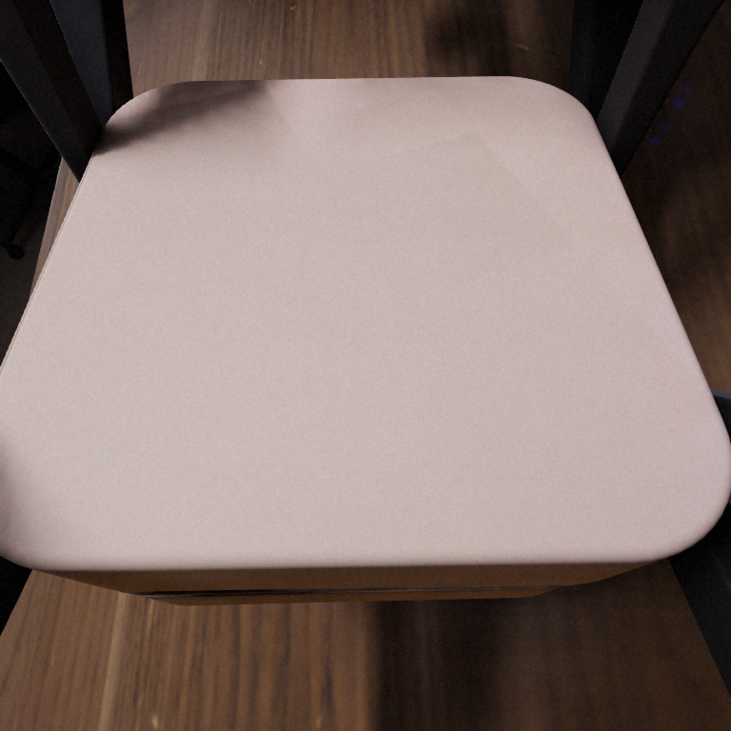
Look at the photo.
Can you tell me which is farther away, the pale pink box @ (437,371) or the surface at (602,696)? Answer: The surface at (602,696)
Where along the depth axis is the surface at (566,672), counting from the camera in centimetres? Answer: 12.6 centimetres
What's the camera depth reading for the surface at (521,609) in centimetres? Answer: 13.5 centimetres
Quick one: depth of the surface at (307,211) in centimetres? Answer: 8.2 centimetres
